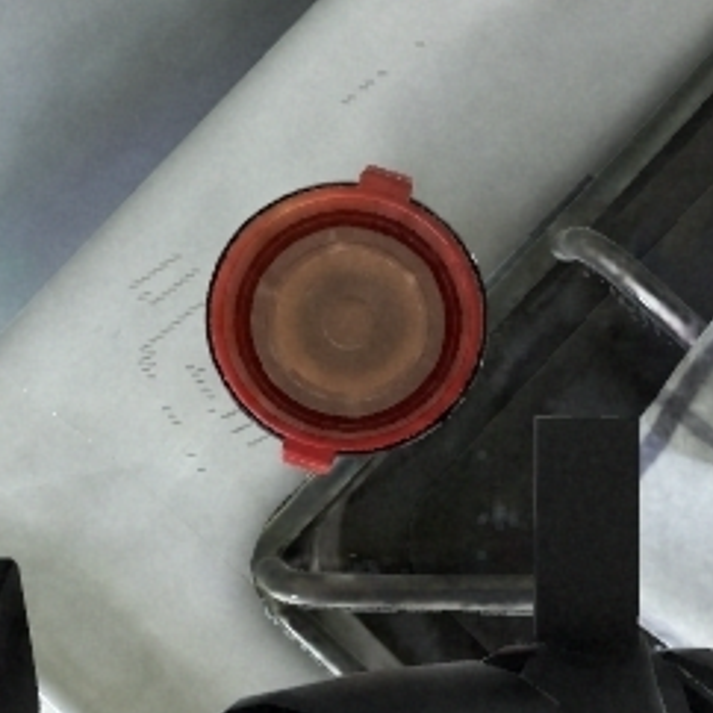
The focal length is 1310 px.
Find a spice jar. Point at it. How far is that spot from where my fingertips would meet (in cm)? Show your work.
Where the fingertips would meet: at (392, 577), depth ≈ 13.8 cm
Spice jar: at (316, 352), depth ≈ 20.3 cm
Ahead = object depth - fingertip depth = 20.3 - 13.8 = 6.5 cm
Right of the fingertips ≈ -1.2 cm
Down from the fingertips ≈ -2.4 cm
Total distance = √(ahead² + right² + down²) = √(6.5² + (-1.2)² + (-2.4)²) = 7.0 cm
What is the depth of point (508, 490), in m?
0.324
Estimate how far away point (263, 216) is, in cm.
18.2
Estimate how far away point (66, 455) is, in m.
0.299
